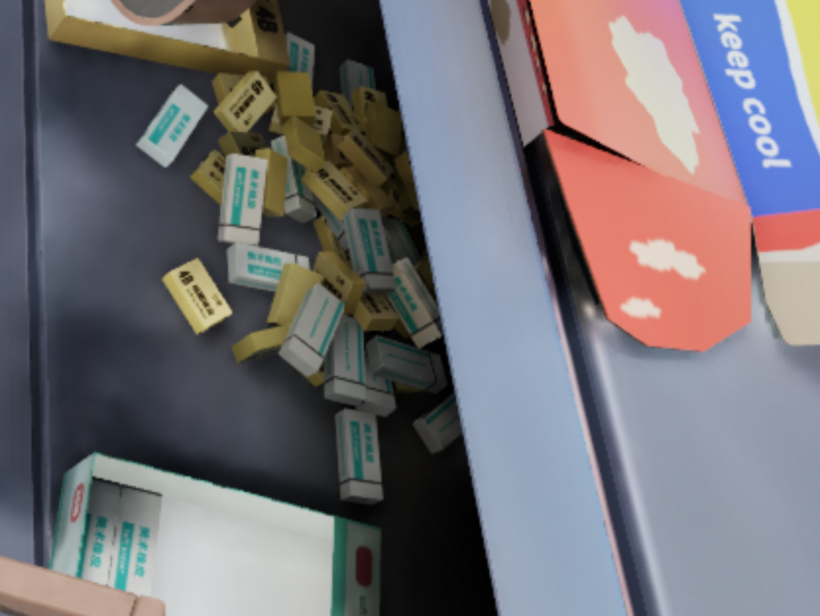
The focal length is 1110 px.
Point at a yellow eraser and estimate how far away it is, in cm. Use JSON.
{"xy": [240, 113], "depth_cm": 68.2}
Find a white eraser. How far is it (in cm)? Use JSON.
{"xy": [427, 327], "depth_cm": 66.3}
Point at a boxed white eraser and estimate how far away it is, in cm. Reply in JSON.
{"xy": [130, 550], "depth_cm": 52.4}
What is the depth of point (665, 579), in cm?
24.8
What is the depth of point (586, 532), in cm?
25.0
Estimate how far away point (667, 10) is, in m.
0.35
